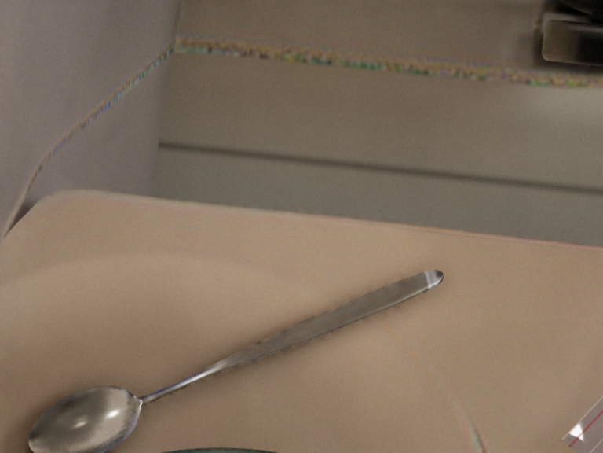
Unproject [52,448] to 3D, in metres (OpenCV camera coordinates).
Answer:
(-0.095, 0.085, 0.590)

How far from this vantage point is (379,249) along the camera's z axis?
0.60m

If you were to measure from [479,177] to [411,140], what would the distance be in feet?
0.14

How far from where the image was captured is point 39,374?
1.987 ft

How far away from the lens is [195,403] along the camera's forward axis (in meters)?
0.60

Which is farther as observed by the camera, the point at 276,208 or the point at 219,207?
the point at 276,208

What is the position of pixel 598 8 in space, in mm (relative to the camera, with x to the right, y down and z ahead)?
(164, -120, 854)

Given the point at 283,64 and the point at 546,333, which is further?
the point at 283,64

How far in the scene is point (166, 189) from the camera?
2.859 ft

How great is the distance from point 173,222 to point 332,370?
0.284 ft

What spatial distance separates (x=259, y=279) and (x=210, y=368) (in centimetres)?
4.0

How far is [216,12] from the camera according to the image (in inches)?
35.12

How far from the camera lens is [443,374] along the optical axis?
59.0 centimetres

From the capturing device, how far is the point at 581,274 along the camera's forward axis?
0.59 m

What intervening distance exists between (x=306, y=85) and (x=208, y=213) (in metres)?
0.28

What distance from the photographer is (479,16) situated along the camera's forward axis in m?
0.88

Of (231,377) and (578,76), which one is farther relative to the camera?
(578,76)
